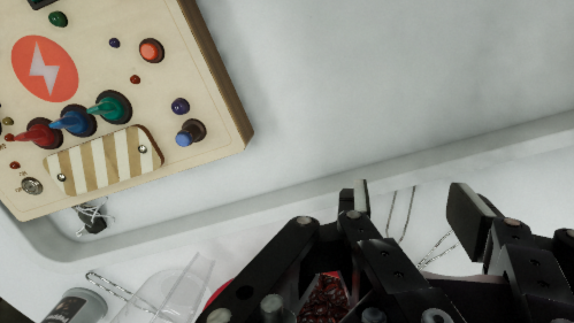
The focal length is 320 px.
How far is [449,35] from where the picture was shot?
195 mm

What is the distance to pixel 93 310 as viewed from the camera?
32.9 centimetres

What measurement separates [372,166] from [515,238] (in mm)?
136

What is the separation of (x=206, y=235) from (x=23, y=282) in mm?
228

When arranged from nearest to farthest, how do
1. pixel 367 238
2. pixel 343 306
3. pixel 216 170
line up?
1. pixel 367 238
2. pixel 216 170
3. pixel 343 306

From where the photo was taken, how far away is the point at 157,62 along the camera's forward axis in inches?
7.72

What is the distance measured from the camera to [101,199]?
28.4 centimetres

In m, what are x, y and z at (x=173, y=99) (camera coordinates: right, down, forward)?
(-0.071, -0.039, 0.207)

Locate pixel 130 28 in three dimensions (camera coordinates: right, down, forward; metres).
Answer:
(-0.089, -0.077, 0.192)

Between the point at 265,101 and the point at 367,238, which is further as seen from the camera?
the point at 265,101

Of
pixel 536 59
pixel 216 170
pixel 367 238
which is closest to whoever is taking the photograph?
pixel 367 238

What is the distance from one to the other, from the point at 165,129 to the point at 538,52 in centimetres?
25.1

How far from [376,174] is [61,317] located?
1.022ft

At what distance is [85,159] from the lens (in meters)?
0.228

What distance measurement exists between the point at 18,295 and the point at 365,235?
0.405 metres

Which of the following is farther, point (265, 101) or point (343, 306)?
point (343, 306)

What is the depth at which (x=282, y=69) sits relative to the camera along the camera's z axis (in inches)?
8.61

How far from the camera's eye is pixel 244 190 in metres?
0.264

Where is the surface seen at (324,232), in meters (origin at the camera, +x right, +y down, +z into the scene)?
(0.015, 0.027, 0.118)

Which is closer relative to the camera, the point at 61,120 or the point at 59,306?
the point at 61,120

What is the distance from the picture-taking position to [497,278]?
0.086m

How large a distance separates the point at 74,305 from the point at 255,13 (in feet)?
1.036

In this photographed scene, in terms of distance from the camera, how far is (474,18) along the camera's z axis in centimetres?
18.9
